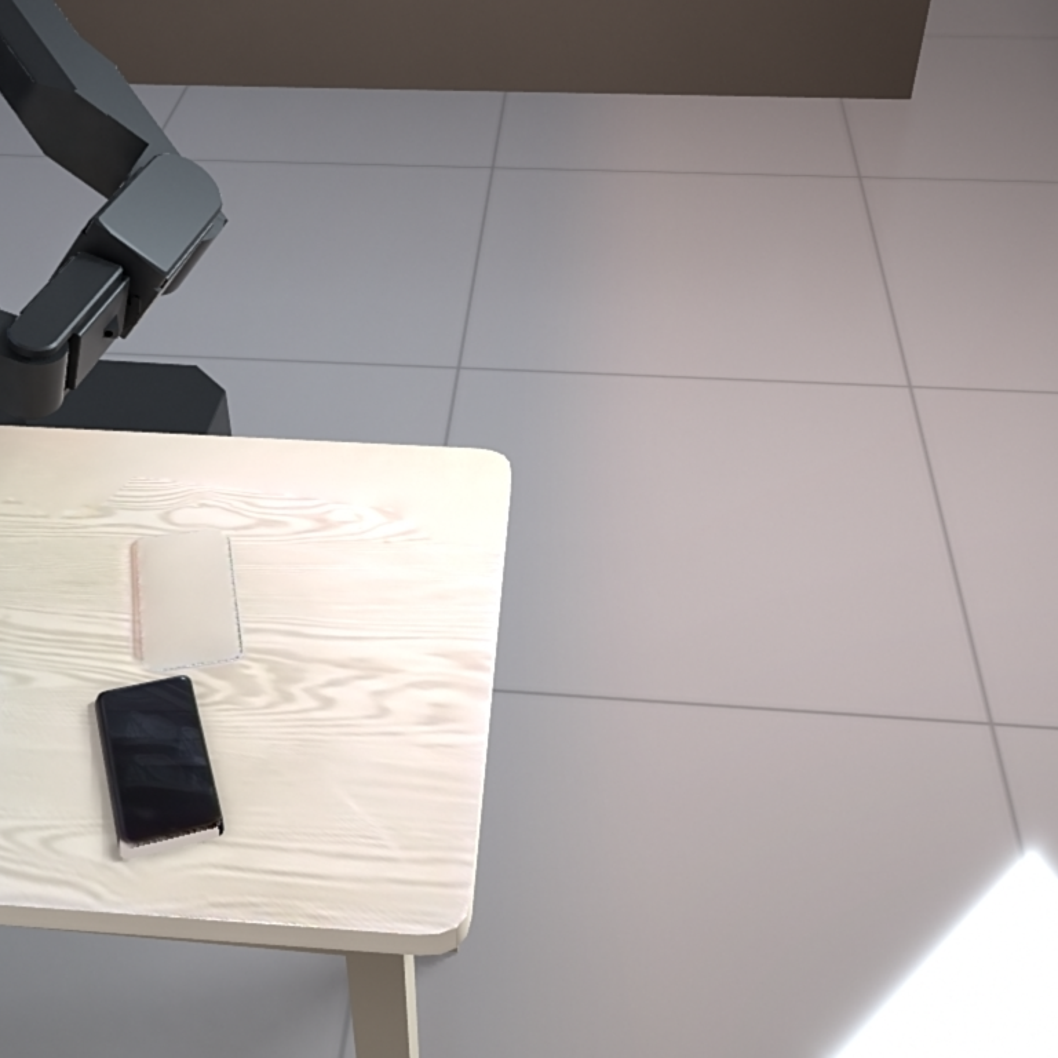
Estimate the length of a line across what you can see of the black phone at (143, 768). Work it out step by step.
Actual span ≈ 8.2 cm
Edges: (106, 777), (209, 755)
Apparent span = √((209 - 106)² + (777 - 755)²) = 105 px
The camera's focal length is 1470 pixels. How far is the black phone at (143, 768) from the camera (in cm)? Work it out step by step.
Distance from the camera = focal length · actual span / apparent span = 1470 · 8.2 / 105 = 114.8 cm
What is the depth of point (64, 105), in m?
1.405
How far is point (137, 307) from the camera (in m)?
1.324
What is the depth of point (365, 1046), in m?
1.197
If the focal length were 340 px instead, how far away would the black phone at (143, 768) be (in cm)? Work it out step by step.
Distance from the camera = focal length · actual span / apparent span = 340 · 8.2 / 105 = 26.6 cm
